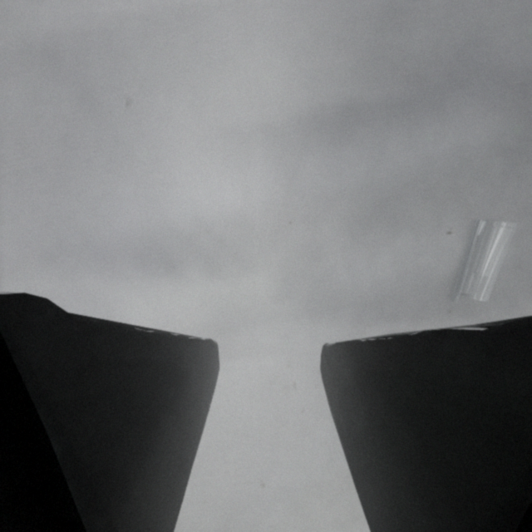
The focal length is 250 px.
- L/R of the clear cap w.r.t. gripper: Right
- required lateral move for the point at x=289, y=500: Right
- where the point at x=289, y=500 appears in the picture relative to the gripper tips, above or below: Below
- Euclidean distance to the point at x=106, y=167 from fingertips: 11.2 cm
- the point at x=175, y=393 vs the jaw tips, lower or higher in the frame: Lower
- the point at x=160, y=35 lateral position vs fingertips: Left: 4.6 cm
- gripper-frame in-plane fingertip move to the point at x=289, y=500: Right: 1.6 cm / down: 17.5 cm
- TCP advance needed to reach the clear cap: 4.9 cm
